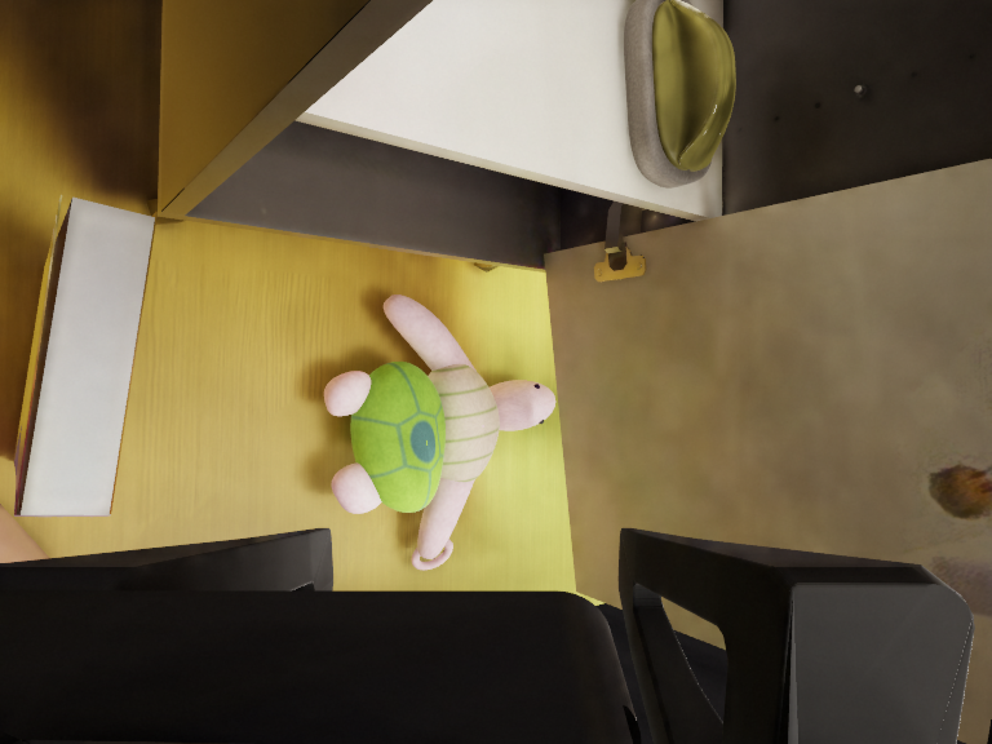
Question: Does pointing the jaws straight at the green oval container at x=667, y=154 require an upward or a downward shift in the gripper camera image?
Answer: Up.

Question: Left or right of the claw is the green oval container at x=667, y=154?
Answer: Right.

Question: gripper pushed 80 centimeters where it points... still short of the green oval container at x=667, y=154? (yes/no)
Answer: No.

Question: Which direction and how far sideways to align the fingertips with the spot at pixel x=882, y=226 (centimetres)?
Answer: 25 centimeters right.

Question: Shift the hand to face the spot at pixel x=490, y=8: how much over and up or down (centimetres)?
Answer: 0 centimeters right / 21 centimeters up.

Question: fingertips to the spot at pixel x=882, y=226, forward component along the gripper's pointing direction only (centimetres)?
Answer: 30 centimeters.

